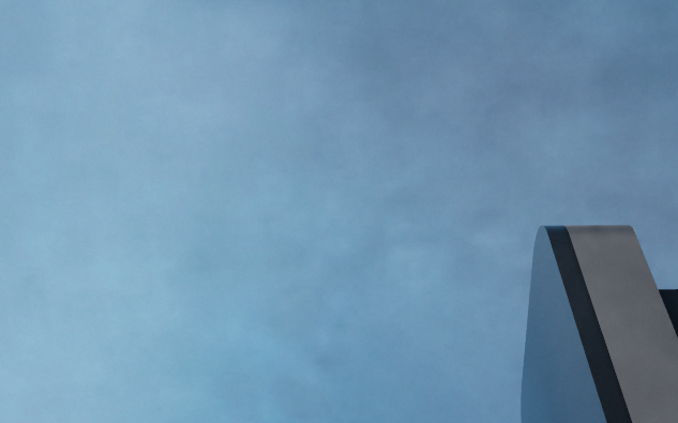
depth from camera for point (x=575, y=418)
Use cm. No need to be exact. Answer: 11
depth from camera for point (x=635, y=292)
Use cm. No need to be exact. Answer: 12
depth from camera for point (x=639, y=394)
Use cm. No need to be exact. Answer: 11
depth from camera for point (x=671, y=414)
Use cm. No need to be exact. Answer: 10
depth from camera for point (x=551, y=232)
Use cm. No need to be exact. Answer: 12
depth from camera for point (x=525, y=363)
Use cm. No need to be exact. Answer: 14
